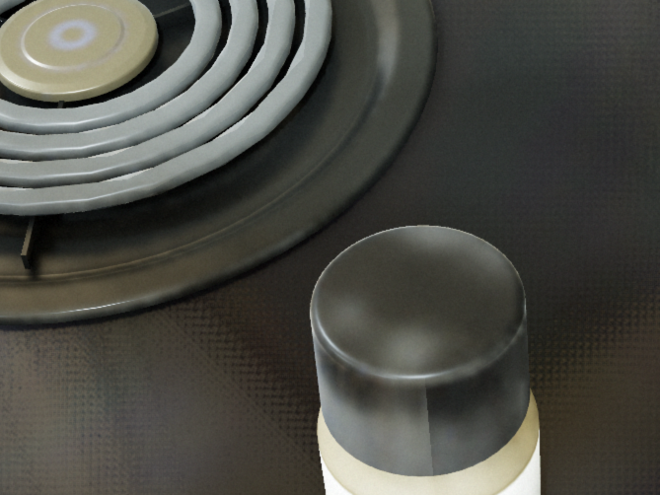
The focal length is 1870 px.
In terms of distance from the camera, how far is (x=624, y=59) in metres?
0.520

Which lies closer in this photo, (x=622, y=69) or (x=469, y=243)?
(x=469, y=243)

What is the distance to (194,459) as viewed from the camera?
0.433 metres

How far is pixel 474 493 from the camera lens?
1.119ft

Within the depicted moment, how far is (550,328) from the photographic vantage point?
451 millimetres

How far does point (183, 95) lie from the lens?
509mm

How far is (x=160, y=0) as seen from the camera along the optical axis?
55.9cm

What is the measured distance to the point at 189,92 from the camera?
0.510 meters

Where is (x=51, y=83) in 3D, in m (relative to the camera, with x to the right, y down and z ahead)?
(-0.077, -0.046, 0.521)

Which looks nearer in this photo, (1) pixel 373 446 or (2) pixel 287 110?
(1) pixel 373 446

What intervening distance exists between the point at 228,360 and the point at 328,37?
114 millimetres

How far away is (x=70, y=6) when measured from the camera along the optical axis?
545 millimetres

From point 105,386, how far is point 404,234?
5.23 inches

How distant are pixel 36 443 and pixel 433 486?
0.442ft

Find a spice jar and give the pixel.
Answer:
(380,318)

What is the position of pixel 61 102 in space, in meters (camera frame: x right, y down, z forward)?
(-0.075, -0.040, 0.520)

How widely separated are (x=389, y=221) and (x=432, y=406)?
0.535 ft

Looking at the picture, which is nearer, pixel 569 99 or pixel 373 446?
pixel 373 446
